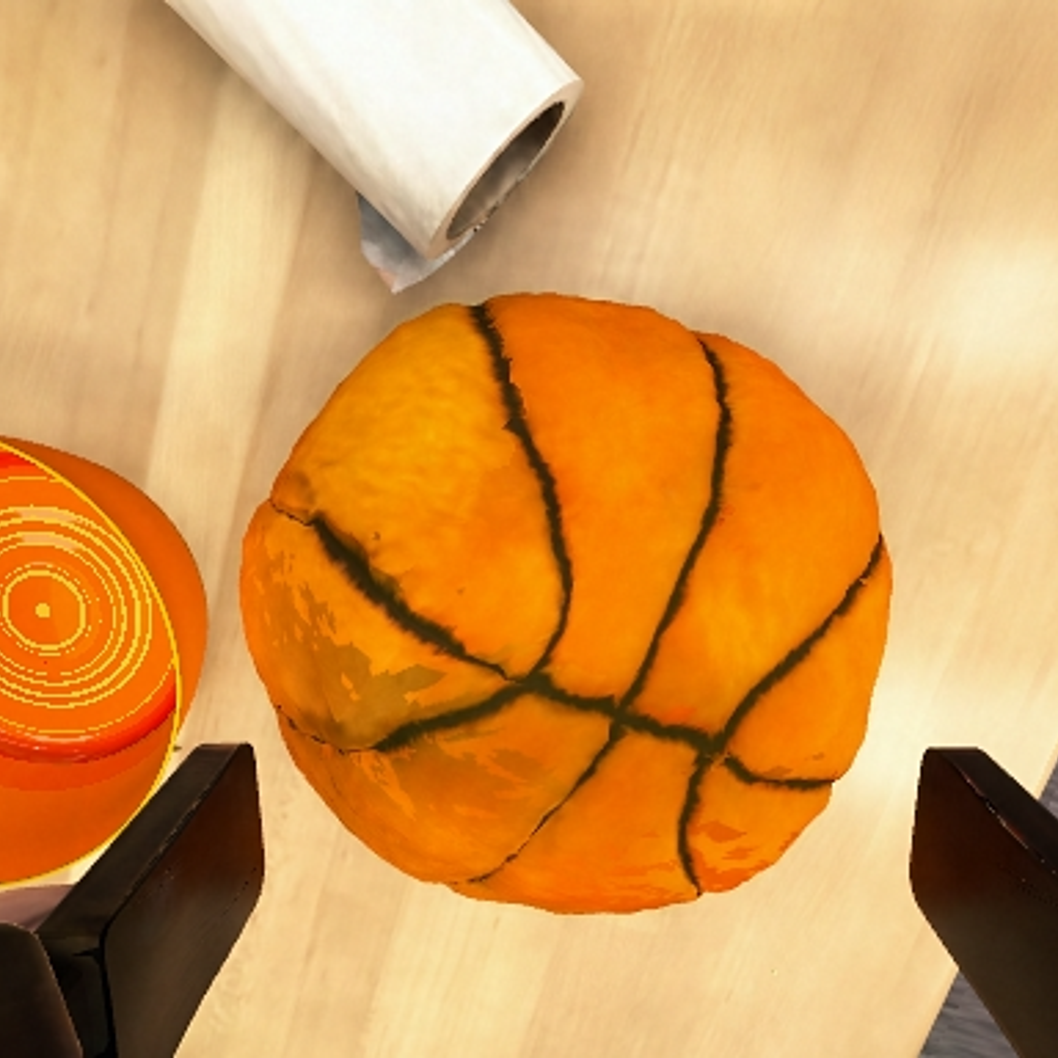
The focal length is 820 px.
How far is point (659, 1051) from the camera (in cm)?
27.7
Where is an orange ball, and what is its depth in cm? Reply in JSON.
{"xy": [654, 692], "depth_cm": 13.9}
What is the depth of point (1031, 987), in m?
0.081
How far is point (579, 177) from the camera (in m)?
0.218
